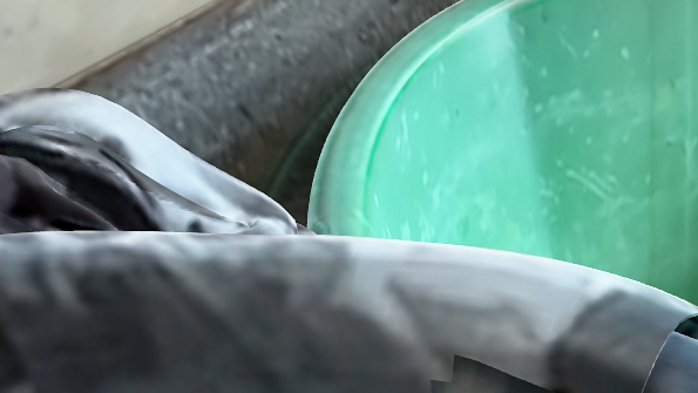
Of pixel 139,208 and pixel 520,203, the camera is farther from pixel 520,203.
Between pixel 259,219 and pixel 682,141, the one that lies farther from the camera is pixel 682,141.
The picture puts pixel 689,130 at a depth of 51 centimetres.
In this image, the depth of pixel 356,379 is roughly 16 centimetres.
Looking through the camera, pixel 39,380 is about 17 centimetres away.
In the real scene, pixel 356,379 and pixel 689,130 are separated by 37 centimetres, point to point.
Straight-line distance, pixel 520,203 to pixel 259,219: 19 centimetres.
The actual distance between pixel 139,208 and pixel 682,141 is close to 28 centimetres.
